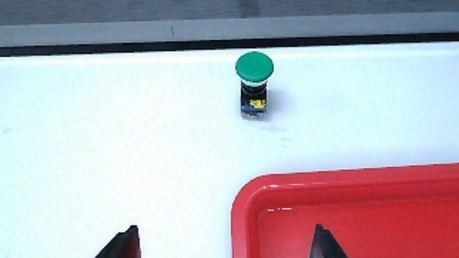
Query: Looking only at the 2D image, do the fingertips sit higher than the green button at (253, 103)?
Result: no
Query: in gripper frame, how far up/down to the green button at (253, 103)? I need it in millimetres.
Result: down by 12
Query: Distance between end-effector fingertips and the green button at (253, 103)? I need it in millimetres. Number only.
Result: 189
